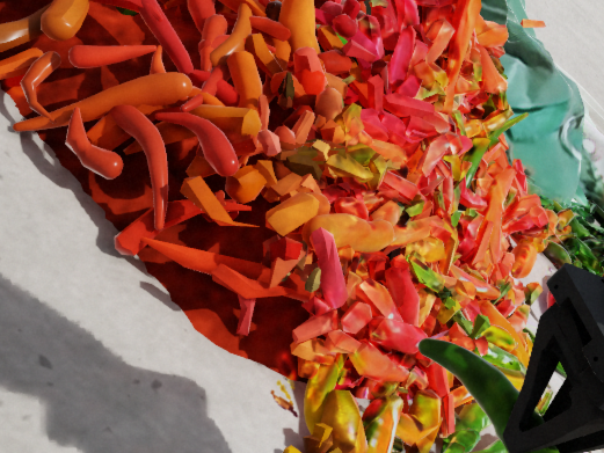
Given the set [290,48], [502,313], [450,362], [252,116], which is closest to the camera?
[450,362]

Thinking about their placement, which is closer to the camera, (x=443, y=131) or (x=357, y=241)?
(x=357, y=241)

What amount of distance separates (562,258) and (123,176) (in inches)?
25.81

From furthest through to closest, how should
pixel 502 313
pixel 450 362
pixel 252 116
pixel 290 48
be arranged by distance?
pixel 502 313 → pixel 290 48 → pixel 252 116 → pixel 450 362

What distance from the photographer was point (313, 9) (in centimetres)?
71.2

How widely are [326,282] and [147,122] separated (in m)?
0.18

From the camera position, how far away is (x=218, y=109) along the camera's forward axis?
635mm

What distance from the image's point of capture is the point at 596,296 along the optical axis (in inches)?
15.06

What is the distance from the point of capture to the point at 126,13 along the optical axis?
750 mm

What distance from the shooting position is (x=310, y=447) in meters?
0.57

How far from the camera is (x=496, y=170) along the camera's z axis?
95.3cm

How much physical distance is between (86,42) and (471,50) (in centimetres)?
36.8

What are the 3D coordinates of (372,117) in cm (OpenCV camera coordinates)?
(6.0, -9.3, 70.7)

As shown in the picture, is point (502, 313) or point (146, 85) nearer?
point (146, 85)

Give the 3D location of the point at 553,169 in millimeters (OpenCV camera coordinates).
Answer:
(378, -86, 1219)

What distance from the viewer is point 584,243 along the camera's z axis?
1150 millimetres

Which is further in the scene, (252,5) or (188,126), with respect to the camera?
(252,5)

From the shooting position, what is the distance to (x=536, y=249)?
1029 mm

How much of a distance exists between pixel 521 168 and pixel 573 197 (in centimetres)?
24.3

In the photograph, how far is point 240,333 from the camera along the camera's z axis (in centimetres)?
62.0

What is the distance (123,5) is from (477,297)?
418mm

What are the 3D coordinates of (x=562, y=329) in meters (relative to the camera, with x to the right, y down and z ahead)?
(0.130, 0.051, 0.399)

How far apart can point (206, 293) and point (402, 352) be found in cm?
15.4
